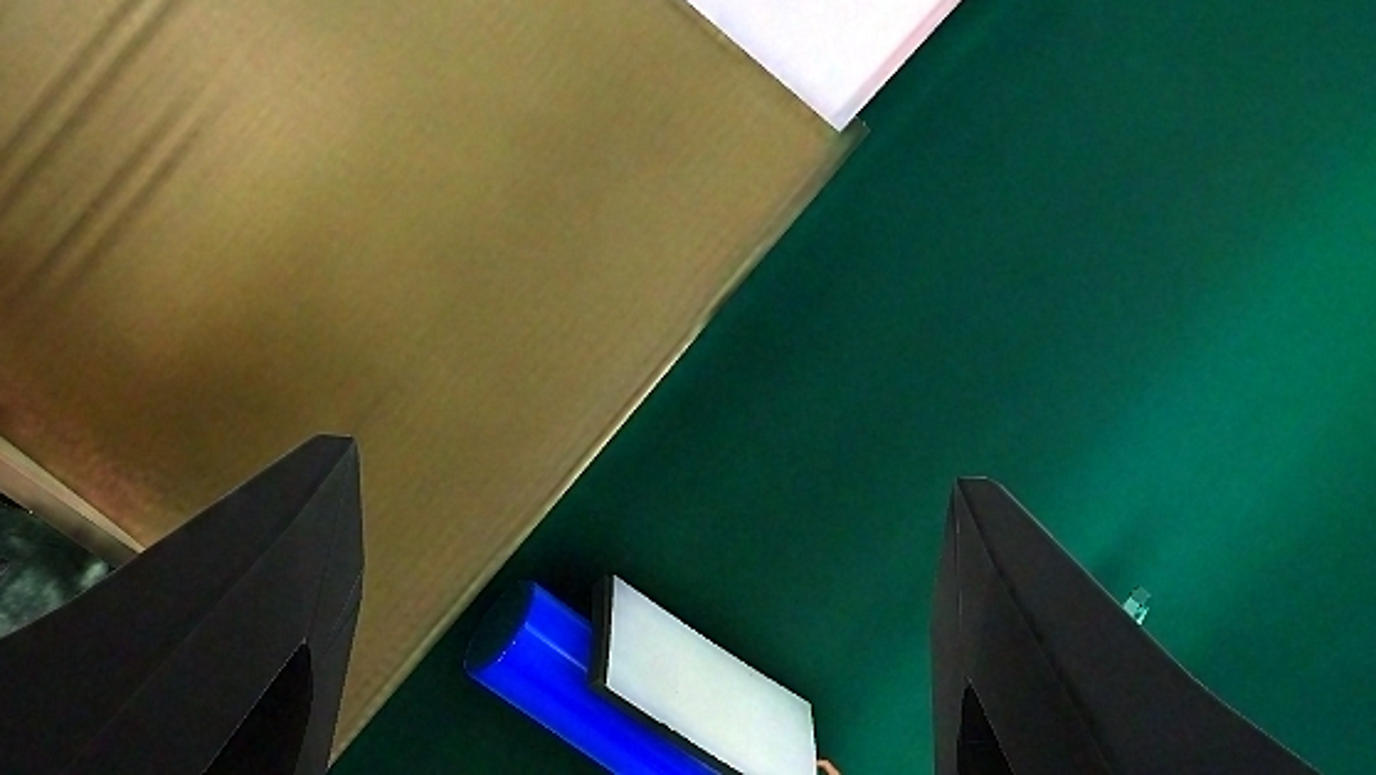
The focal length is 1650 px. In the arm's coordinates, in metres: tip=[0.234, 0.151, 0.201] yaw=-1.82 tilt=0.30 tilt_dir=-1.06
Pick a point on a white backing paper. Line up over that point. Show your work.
White backing paper: at (770, 719)
Spot straight below the gripper: (486, 35)
Error right in the picture ~ 0.058 m
Error up in the picture ~ -0.134 m
Picture right, in the arm's axes = (cos(yaw), sin(yaw)) = (cos(-1.82), sin(-1.82)) = (-0.247, -0.969)
Picture up, in the arm's axes = (-sin(yaw), cos(yaw)) = (0.969, -0.247)
Move = error right * picture right + error up * picture up = 0.058 * (-0.247, -0.969) + (-0.134) * (0.969, -0.247) = (-0.144, -0.023) m
New position = tip + move = (0.234, 0.151) + (-0.144, -0.023) = (0.090, 0.128) m
Distance to move = sqrt((-0.144)**2 + (-0.023)**2) = 0.146 m
Lined up already (within 0.02 m)? 0.146 >= 0.02, so no
